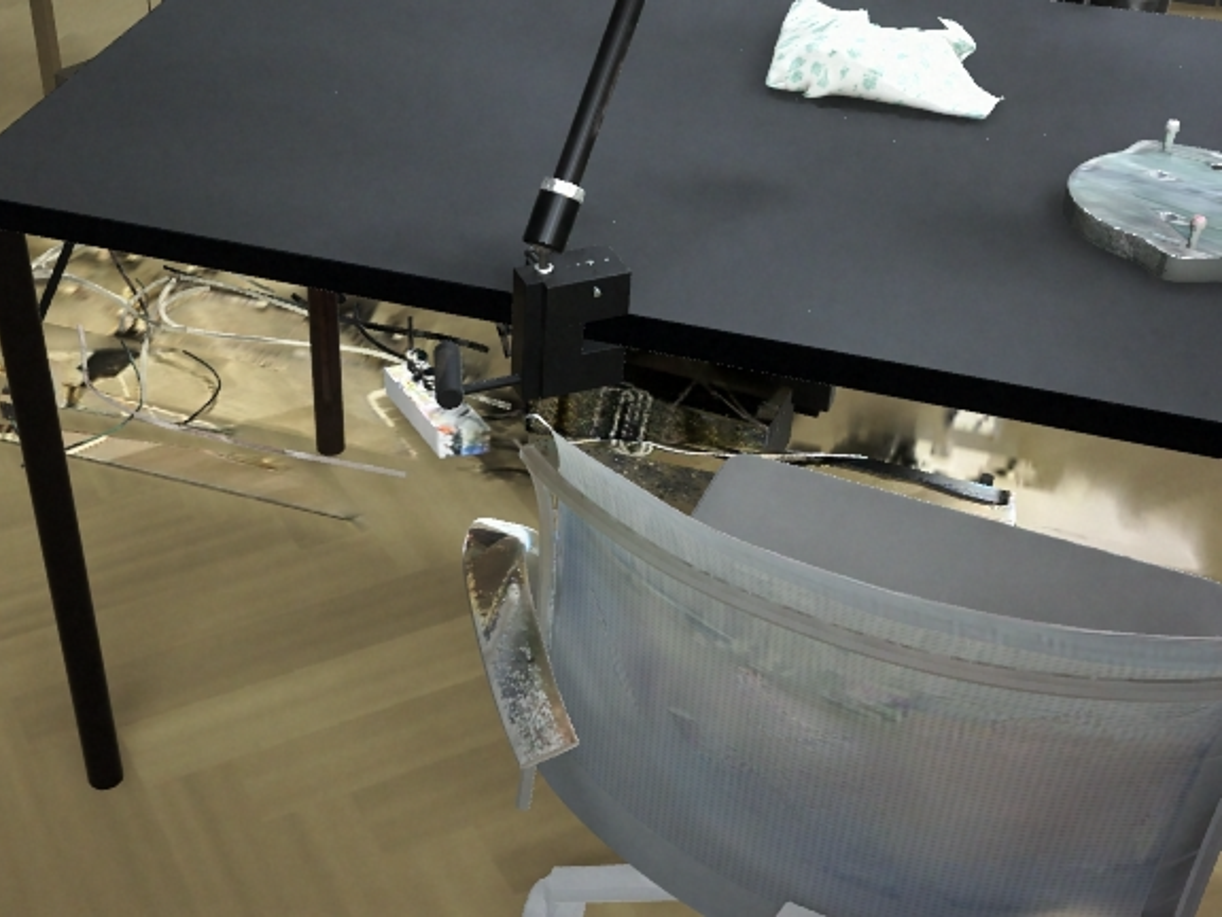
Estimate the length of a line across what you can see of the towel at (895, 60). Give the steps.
True size ≈ 16.5 cm
Endpoints: (776, 43), (965, 71)
Size in pixels = √((965 - 776)² + (71 - 43)²) = 191 px
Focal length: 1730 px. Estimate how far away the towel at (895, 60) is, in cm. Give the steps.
Distance = focal length · true size / size in pixels = 1730 · 16.5 / 191 = 149.5 cm
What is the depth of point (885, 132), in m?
1.476
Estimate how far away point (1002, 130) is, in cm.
147.5
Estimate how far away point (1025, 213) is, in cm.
136.2
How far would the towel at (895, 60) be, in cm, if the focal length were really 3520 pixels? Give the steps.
Distance = focal length · true size / size in pixels = 3520 · 16.5 / 191 = 304.1 cm
